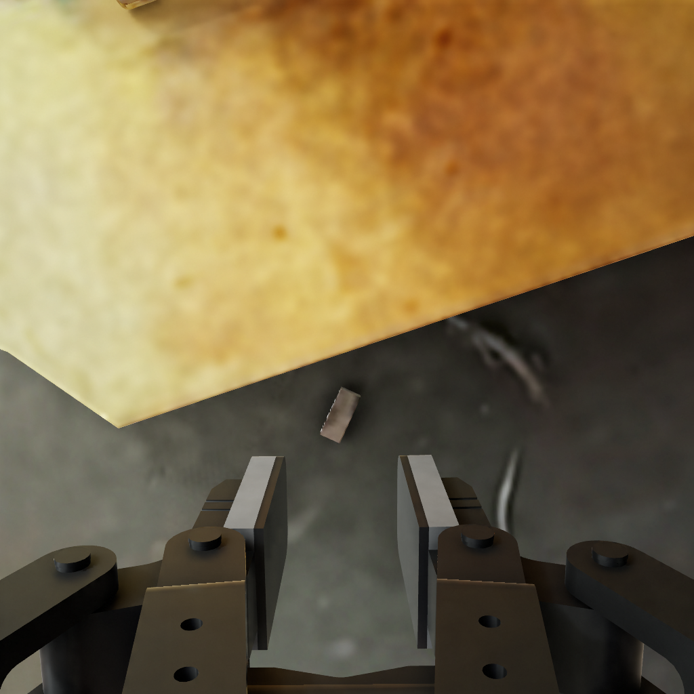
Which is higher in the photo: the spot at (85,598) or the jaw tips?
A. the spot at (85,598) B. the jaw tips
B
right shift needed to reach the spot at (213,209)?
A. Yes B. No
B
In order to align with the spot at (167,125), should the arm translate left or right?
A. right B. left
B
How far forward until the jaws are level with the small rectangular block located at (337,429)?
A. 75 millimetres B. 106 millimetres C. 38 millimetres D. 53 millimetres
D
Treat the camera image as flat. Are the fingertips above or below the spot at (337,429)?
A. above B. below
B
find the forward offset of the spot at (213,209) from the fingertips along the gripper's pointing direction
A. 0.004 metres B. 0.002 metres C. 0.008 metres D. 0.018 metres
D
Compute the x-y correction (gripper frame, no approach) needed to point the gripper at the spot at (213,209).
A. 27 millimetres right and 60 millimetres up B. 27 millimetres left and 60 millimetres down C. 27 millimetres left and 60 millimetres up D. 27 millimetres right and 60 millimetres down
C
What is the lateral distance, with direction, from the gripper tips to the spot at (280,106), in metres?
0.013 metres left
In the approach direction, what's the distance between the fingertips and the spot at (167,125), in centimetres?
2.1 centimetres
